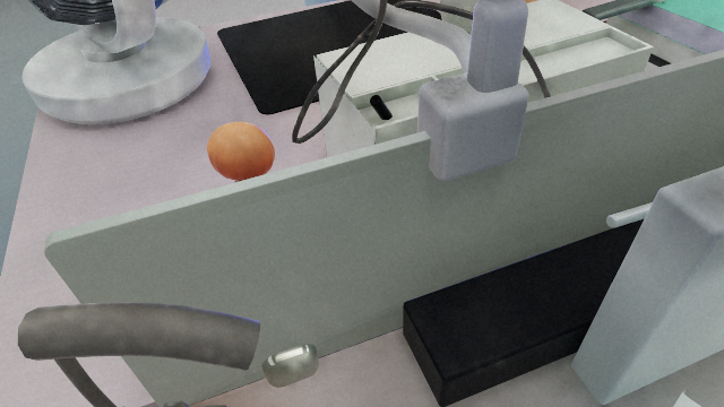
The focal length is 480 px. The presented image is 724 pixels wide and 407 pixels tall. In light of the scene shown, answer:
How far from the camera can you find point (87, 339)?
158 mm

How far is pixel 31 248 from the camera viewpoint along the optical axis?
0.415 m

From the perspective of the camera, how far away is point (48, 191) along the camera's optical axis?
0.469 m

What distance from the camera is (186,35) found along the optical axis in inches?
24.16

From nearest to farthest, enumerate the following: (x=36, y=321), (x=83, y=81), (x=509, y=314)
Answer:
(x=36, y=321) < (x=509, y=314) < (x=83, y=81)

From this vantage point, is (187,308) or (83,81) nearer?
(187,308)

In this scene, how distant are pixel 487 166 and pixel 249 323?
14.0 cm

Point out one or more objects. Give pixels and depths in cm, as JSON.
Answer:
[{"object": "fan", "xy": [135, 78], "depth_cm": 53.8}]

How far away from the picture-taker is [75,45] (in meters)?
0.606

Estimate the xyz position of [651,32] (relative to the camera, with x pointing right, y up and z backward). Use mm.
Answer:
(297, 176, -498)

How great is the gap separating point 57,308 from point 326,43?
0.563 metres

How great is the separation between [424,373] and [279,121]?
0.331 m

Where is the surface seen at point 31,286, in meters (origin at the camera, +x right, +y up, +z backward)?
(-0.262, -0.066, -0.384)

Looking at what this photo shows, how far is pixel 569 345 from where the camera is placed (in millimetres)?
304

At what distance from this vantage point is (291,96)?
568mm

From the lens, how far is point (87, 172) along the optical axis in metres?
0.488

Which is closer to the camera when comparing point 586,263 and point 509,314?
point 509,314

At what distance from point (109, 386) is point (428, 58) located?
1.052ft
